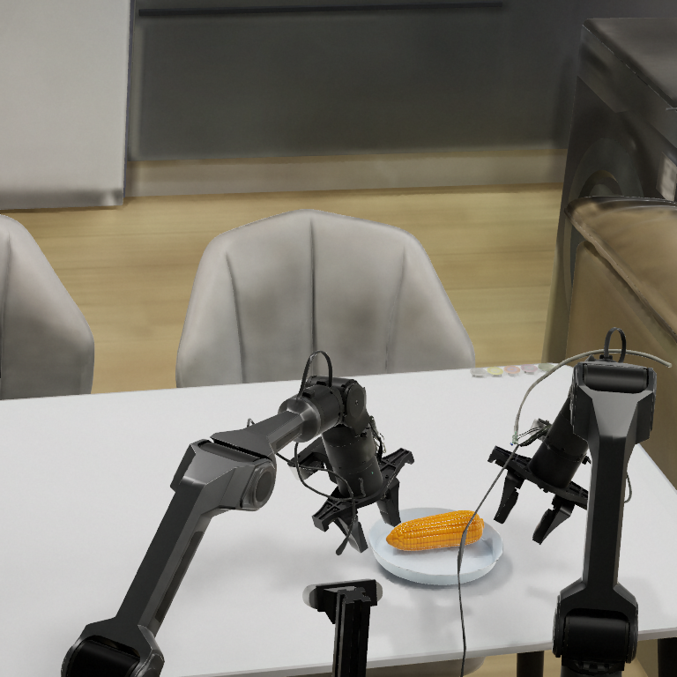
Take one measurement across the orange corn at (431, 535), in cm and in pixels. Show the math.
Physical size ~ 4.4 cm
Endpoints: (429, 515), (433, 549)
Size in pixels = sqrt((433 - 429)**2 + (549 - 515)**2) = 34 px
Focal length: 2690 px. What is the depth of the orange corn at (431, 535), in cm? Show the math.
Distance = focal length * physical size / size in pixels = 2690 * 4.4 / 34 = 348.1 cm
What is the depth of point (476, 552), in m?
3.563
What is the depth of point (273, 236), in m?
4.165
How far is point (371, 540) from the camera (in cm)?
354.9
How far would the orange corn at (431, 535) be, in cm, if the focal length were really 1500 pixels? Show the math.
Distance = focal length * physical size / size in pixels = 1500 * 4.4 / 34 = 194.1 cm
